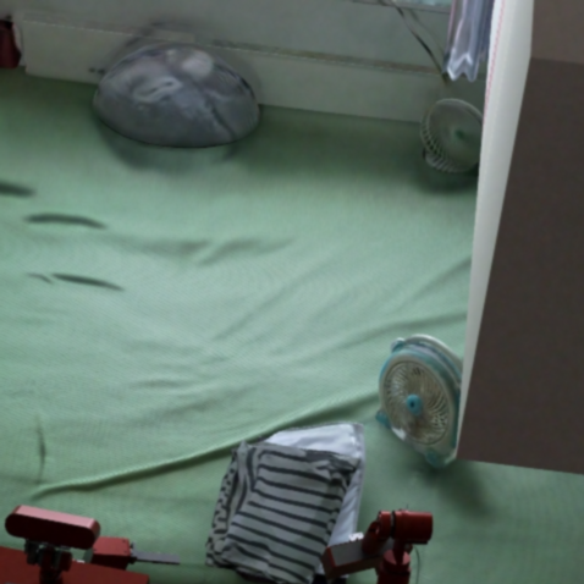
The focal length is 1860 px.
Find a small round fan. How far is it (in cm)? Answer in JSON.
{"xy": [462, 132], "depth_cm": 468.2}
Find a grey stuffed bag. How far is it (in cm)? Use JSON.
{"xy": [171, 100], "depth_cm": 466.1}
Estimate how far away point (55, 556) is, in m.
3.122
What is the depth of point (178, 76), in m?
4.645
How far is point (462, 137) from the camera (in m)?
4.690
